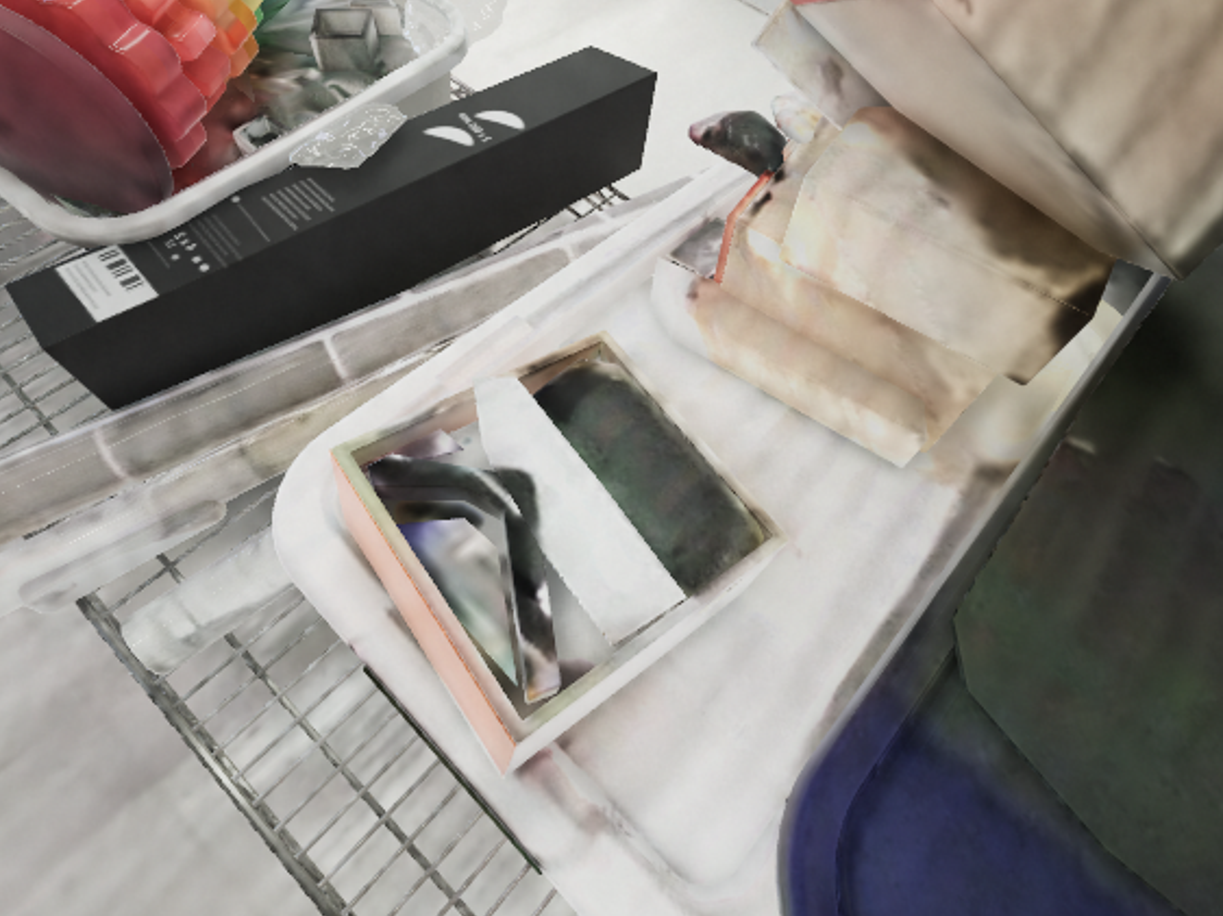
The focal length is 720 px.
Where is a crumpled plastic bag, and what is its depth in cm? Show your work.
Pixel: (360, 129)
Endpoints: (311, 165), (400, 112)
Apparent size = √((400 − 311)² + (165 − 112)²) = 104 px
Actual size ≈ 7.8 cm
Distance = focal length × actual size / apparent size = 720 × 7.8 / 104 = 54.0 cm
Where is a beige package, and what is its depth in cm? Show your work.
Pixel: (895, 323)
Endpoints: (787, 404), (938, 139)
Apparent size = √((938 − 787)² + (404 − 139)²) = 305 px
Actual size ≈ 15.0 cm
Distance = focal length × actual size / apparent size = 720 × 15.0 / 305 = 35.4 cm
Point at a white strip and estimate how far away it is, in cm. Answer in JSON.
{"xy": [636, 586], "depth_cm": 26.6}
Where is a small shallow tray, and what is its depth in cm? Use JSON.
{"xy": [368, 518], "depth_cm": 26.5}
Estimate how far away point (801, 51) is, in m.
0.30
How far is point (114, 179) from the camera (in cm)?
45.0
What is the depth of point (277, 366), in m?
0.50
